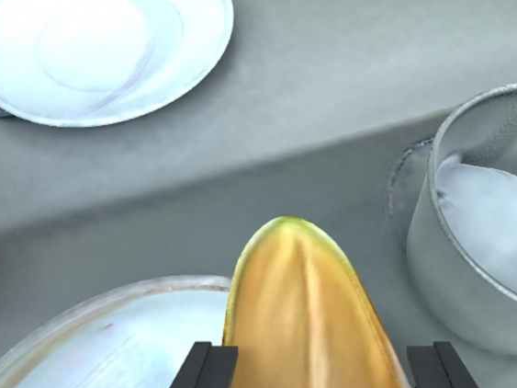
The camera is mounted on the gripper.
<question>In the wrist cam view, is the white saucer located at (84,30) up or down from where the gripper points, and by how much?
[A] 11 centimetres up
[B] 11 centimetres down</question>
<answer>A</answer>
<question>How far apart sideways are the gripper tips and the white saucer, and in what direction?
[A] 18 centimetres to the right
[B] 18 centimetres to the left</question>
<answer>B</answer>
<question>Determine if the end effector, advanced 64 centimetres along its pointing direction, would still be short of the white saucer.
[A] No
[B] Yes</question>
<answer>A</answer>
